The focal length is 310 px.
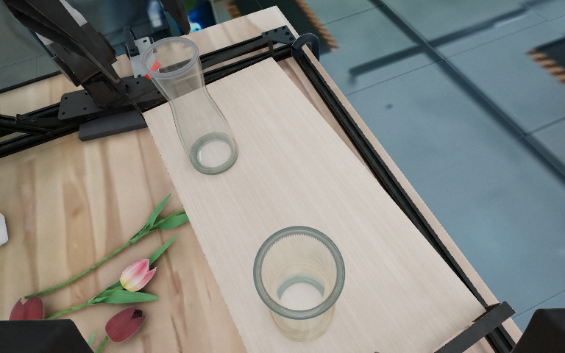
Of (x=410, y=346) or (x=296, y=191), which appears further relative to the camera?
(x=296, y=191)

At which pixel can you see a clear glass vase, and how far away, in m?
[177, 84], 0.246 m

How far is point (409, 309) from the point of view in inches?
10.85

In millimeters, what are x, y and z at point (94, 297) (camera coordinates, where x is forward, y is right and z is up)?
(430, -260, -168)

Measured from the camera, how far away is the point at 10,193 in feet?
1.783

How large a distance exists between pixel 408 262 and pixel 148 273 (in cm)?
34.3

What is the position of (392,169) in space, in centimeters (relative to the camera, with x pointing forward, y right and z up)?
(51.6, 18.2, 1.2)

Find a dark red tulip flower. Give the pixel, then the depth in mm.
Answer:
(129,323), 398 mm

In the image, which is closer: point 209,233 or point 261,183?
point 209,233

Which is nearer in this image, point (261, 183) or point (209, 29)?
point (261, 183)

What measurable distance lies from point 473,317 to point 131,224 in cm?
46.9

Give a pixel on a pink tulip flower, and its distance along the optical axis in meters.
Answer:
(136, 276), 0.424 meters

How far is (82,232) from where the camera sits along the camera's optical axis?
497mm

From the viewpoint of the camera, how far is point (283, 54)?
0.652 m

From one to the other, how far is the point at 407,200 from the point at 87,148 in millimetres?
572

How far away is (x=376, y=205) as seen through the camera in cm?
32.7

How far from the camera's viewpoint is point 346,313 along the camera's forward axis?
27.7 centimetres

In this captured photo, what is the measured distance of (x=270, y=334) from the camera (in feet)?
0.897

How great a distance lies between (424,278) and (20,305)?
19.46 inches

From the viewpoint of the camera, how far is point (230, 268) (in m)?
0.304
